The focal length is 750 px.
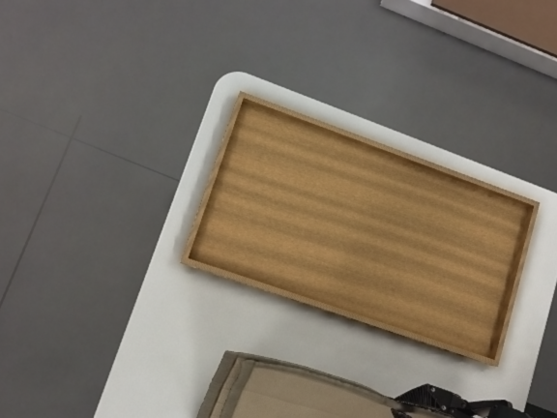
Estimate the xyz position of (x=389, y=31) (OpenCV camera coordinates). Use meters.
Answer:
(0.298, -0.478, 2.017)

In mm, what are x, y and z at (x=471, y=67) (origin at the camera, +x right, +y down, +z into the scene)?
(529, -388, 2041)

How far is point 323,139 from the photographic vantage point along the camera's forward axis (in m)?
1.12

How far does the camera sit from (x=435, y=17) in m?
1.98

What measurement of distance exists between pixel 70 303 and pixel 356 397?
40.62 inches

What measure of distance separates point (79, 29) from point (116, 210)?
460 millimetres

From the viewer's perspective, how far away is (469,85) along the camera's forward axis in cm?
203.3

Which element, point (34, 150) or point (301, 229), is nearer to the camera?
point (301, 229)

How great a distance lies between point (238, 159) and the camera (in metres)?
1.09

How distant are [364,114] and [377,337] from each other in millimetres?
980

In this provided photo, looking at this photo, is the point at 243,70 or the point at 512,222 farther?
the point at 243,70

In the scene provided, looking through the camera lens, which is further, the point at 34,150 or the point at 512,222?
the point at 34,150

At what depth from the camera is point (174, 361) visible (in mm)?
1049

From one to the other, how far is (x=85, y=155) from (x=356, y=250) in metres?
0.96

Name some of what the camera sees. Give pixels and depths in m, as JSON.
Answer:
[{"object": "wooden tray wall", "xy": [323, 127], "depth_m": 1.104}]

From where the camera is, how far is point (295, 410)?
1006mm

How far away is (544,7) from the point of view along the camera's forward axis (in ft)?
6.47

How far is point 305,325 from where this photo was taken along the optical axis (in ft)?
3.56
